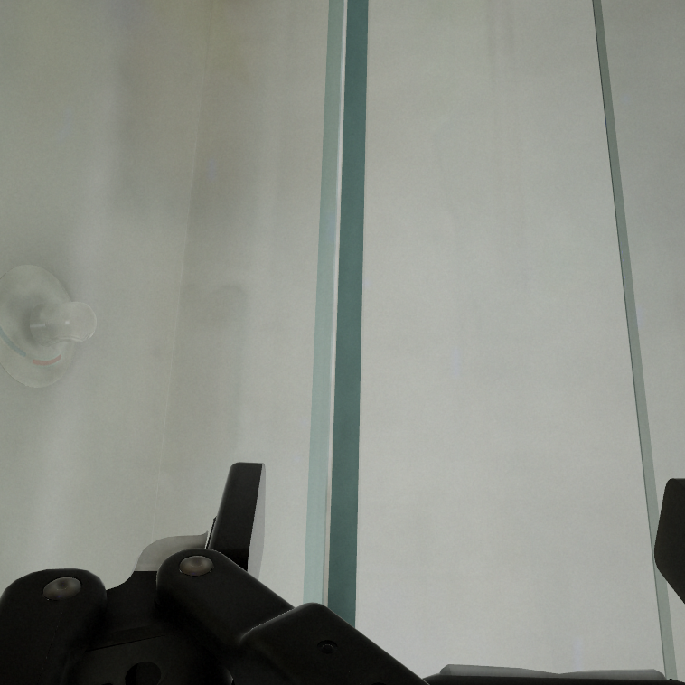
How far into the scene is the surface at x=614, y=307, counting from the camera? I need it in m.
~1.16 metres.
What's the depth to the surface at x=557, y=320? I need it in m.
~1.18 metres.
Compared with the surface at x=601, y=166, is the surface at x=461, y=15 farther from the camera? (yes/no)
Yes.
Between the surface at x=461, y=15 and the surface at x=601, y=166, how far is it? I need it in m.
~0.45 metres.
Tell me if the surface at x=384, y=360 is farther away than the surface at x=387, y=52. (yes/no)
No.
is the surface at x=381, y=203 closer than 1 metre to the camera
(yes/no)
No.
